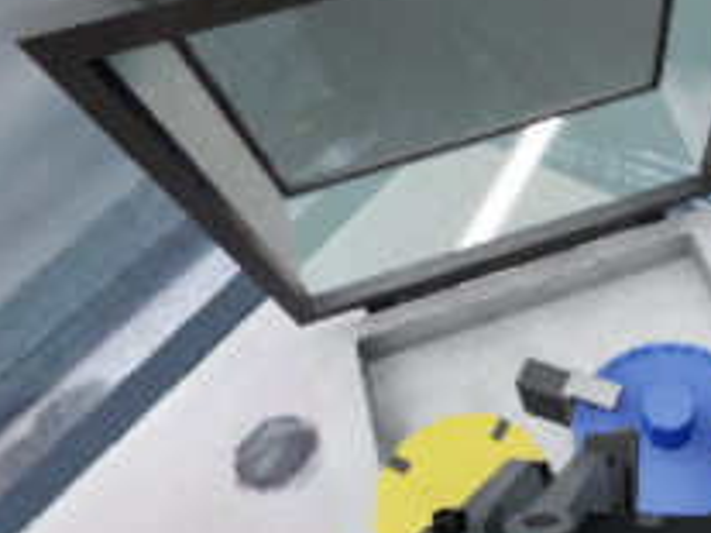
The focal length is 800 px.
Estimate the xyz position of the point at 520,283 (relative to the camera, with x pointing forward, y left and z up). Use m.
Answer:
(0.387, -0.080, -0.009)

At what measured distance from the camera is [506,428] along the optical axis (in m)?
0.286

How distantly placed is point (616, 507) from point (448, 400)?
232 mm

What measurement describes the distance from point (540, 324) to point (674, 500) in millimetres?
150

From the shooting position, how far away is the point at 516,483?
0.447ft

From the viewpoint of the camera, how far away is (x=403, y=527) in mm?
277

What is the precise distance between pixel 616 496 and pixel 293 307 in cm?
24.1

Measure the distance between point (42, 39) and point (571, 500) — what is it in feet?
0.548

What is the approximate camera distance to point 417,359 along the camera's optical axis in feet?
1.331

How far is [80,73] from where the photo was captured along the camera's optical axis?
0.231m

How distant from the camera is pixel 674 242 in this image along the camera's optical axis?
379 mm

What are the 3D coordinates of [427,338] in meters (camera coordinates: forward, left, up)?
(0.406, -0.037, -0.036)

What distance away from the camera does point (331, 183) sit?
0.420m

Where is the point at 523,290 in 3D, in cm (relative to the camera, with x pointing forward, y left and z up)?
(38.9, -8.2, -1.2)

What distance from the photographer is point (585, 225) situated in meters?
0.375

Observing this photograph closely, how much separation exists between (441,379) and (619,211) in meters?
0.119

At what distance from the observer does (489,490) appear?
0.133 metres
